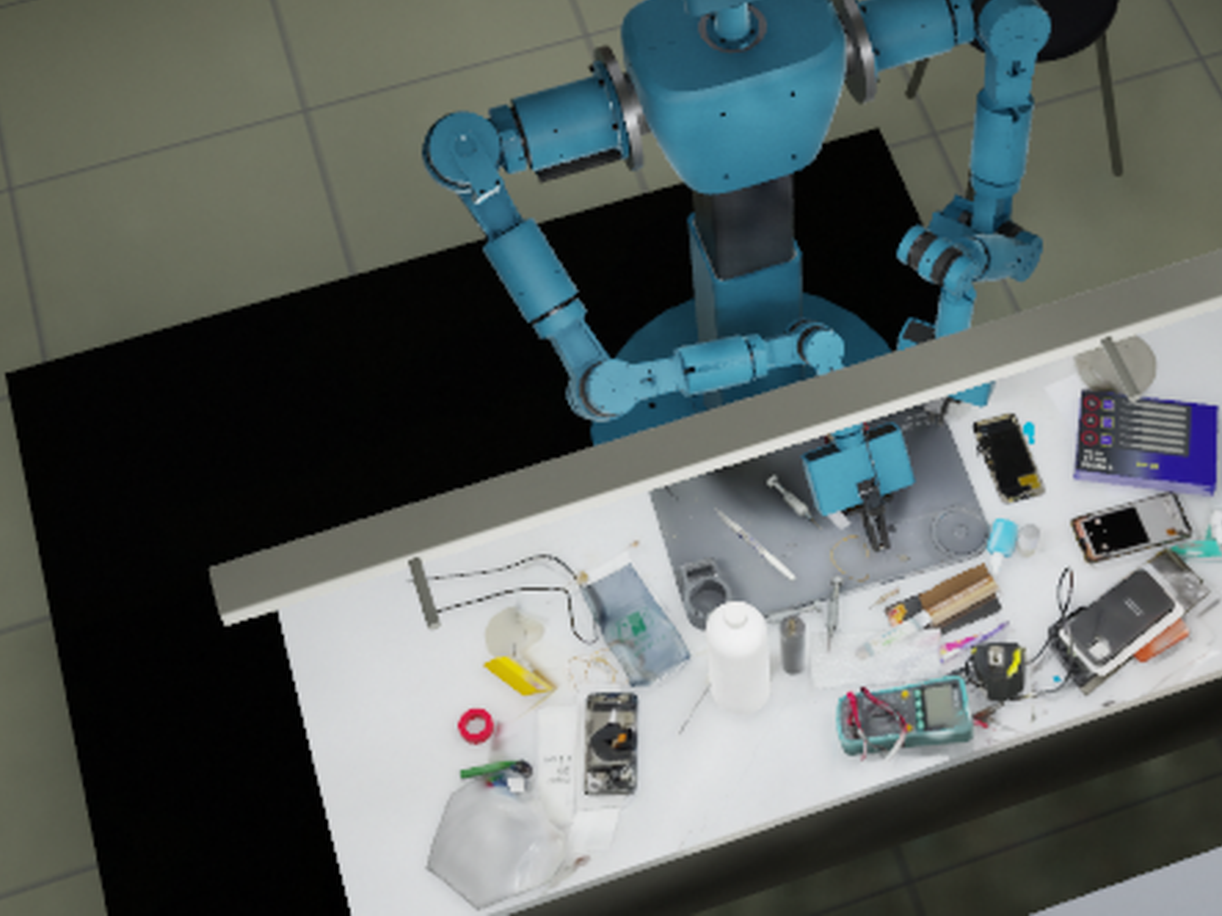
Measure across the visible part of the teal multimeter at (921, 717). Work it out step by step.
True span ≈ 18.4 cm
Opposite edges: (836, 729), (970, 711)
Span in pixels = √((970 − 836)² + (729 − 711)²) = 135 px
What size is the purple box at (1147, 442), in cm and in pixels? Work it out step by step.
True span ≈ 20.6 cm
Opposite edges: (1076, 434), (1216, 451)
Span in pixels = √((1216 − 1076)² + (451 − 434)²) = 141 px
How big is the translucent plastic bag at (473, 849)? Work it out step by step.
True span ≈ 16.8 cm
Opposite edges: (428, 871), (545, 815)
Span in pixels = √((545 − 428)² + (871 − 815)²) = 130 px
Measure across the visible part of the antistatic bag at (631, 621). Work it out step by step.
True span ≈ 9.3 cm
Opposite edges: (604, 637), (661, 604)
Span in pixels = √((661 − 604)² + (637 − 604)²) = 66 px
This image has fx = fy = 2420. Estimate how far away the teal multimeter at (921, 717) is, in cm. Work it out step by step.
Distance from the camera = focal length × true span / span in pixels = 2420 × 18.4 / 135 = 329.8 cm
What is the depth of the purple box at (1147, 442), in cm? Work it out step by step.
Distance from the camera = focal length × true span / span in pixels = 2420 × 20.6 / 141 = 353.6 cm
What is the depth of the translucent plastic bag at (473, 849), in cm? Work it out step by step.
Distance from the camera = focal length × true span / span in pixels = 2420 × 16.8 / 130 = 312.7 cm
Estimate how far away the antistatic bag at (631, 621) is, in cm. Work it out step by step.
Distance from the camera = focal length × true span / span in pixels = 2420 × 9.3 / 66 = 341.0 cm
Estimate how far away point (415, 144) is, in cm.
482.2
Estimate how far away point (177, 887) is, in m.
3.957
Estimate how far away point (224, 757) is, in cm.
408.4
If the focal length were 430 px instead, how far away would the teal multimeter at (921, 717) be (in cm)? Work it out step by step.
Distance from the camera = focal length × true span / span in pixels = 430 × 18.4 / 135 = 58.6 cm
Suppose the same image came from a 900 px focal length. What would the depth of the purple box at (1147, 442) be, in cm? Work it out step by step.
Distance from the camera = focal length × true span / span in pixels = 900 × 20.6 / 141 = 131.5 cm
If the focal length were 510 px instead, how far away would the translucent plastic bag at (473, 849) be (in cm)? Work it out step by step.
Distance from the camera = focal length × true span / span in pixels = 510 × 16.8 / 130 = 65.9 cm
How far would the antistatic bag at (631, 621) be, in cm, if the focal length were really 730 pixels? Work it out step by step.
Distance from the camera = focal length × true span / span in pixels = 730 × 9.3 / 66 = 102.9 cm
